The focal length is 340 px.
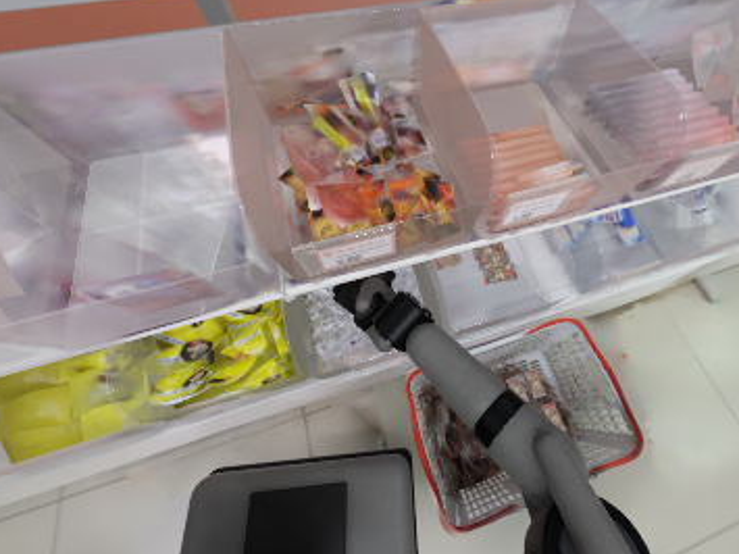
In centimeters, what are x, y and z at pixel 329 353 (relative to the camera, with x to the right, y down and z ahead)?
(-6.6, 13.2, 64.7)

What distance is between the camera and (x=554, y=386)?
979 mm

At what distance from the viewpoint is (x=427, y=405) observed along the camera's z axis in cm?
92.7

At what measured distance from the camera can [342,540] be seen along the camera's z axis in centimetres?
75.8

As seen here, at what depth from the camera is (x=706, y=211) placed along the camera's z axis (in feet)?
2.260

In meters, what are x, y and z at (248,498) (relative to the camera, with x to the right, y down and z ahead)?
(-0.242, 0.456, 0.813)

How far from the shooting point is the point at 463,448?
88.5 cm

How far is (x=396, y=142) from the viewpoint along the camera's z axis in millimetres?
448

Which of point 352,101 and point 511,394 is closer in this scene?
point 511,394

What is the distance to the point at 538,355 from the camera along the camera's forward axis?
101.6cm

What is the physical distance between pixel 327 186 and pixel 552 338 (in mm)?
821

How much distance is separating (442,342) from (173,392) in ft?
1.477

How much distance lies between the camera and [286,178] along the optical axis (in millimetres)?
455

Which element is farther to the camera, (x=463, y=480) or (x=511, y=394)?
(x=463, y=480)

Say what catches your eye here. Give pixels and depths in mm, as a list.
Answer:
- clear bin [719, 44]: 424 mm
- orange pouch [402, 186]: 427 mm

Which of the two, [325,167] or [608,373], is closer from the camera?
[325,167]

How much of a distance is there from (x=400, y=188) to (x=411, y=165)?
0.042 m

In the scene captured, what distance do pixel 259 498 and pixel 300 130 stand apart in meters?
0.753
